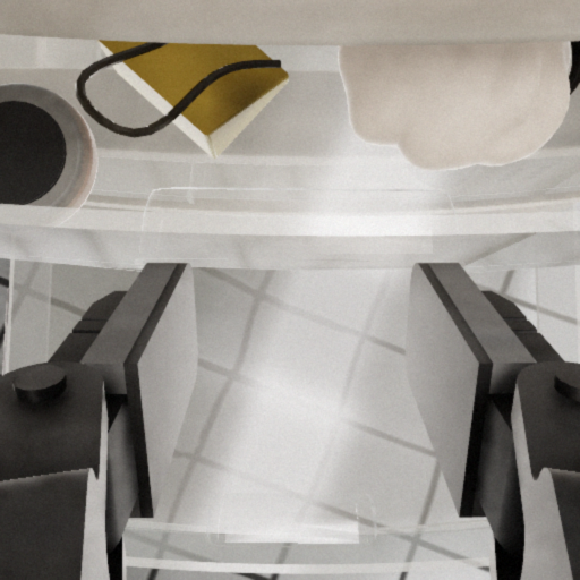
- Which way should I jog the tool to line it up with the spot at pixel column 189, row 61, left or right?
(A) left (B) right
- A
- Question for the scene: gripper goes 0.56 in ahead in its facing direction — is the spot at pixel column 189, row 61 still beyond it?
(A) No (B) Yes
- B
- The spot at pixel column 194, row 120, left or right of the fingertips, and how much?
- Left 0.8 in
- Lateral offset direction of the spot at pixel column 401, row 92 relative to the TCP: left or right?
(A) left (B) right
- B
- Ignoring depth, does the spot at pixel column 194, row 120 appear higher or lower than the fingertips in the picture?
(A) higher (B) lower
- A
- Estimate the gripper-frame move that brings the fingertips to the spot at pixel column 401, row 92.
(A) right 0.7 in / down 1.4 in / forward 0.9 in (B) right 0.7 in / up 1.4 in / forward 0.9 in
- B
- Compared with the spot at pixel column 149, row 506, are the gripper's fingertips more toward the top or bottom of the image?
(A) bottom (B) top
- B
